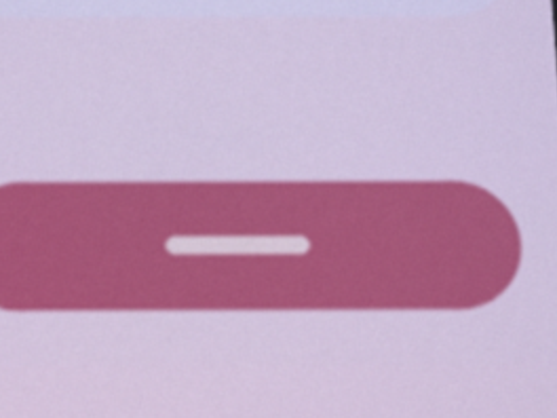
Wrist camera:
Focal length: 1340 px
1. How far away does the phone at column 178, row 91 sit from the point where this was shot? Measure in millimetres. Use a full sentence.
From the lens, the phone at column 178, row 91 is about 137 mm away.
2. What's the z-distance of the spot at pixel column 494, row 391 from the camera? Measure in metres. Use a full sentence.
Along the camera's viewing axis, the spot at pixel column 494, row 391 is 0.13 m out.
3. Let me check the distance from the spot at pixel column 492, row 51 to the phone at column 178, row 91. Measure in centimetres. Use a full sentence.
From the spot at pixel column 492, row 51 to the phone at column 178, row 91 it is 3 cm.
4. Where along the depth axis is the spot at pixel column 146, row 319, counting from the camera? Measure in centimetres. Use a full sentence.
In this image, the depth of the spot at pixel column 146, row 319 is roughly 13 cm.
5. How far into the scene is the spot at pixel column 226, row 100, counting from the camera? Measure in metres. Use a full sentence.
The z-distance from the camera to the spot at pixel column 226, row 100 is 0.14 m.
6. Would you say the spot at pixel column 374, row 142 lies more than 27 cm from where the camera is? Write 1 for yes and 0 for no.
0
